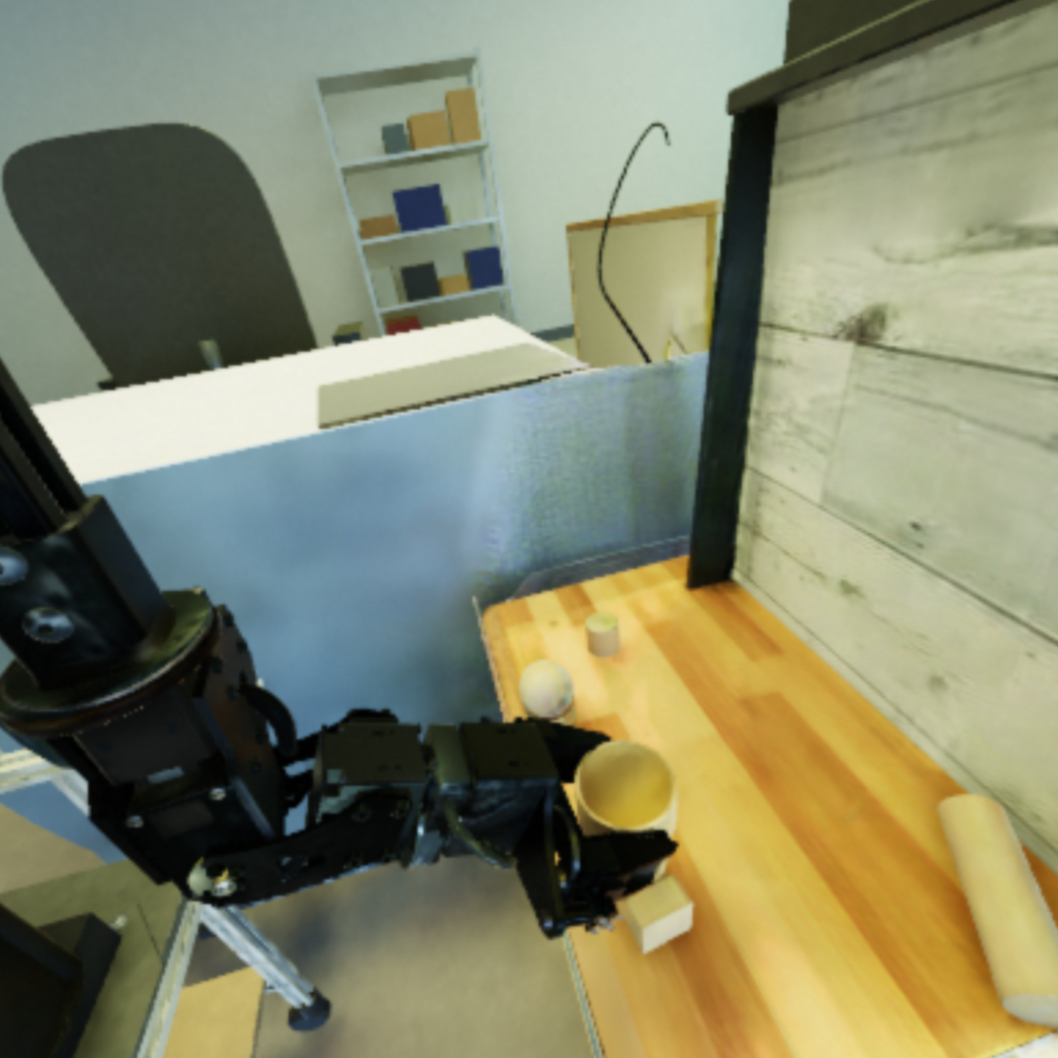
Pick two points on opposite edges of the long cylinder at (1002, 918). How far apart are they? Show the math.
Physical size ≈ 3.1 cm
Edges: (978, 929), (1044, 900)
Size in pixels = √((1044 - 978)² + (929 - 900)²) = 72 px
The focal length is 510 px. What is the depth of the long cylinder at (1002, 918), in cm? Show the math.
Depth = focal length × physical size / size in pixels = 510 × 3.1 / 72 = 22.0 cm
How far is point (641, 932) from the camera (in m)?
0.248
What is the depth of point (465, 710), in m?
0.705
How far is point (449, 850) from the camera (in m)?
0.196
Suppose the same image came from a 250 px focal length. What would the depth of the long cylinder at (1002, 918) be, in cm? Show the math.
Depth = focal length × physical size / size in pixels = 250 × 3.1 / 72 = 10.8 cm
